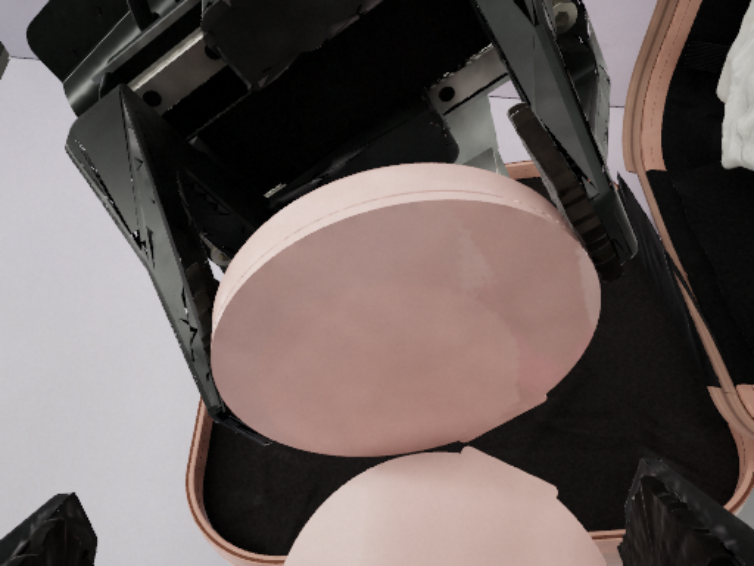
Q: Please report the distance between the fingertips and the point at (377, 34). Give it in inches. Return JSON.
A: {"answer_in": 4.0}
Q: Where does the point at (713, 426) sit, left or right, with respect to the gripper? Return JSON.
A: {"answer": "right"}
Q: tcp to the point at (469, 127) along the approach axis, how far
Give it in inches. Return JSON.
A: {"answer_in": 4.4}
Q: The point at (469, 127), left of the hand or right of it? Return JSON.
A: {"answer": "right"}
Q: how far in front of the tool tip is the point at (713, 426), along the approach
Give it in inches. Return JSON.
A: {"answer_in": 9.1}
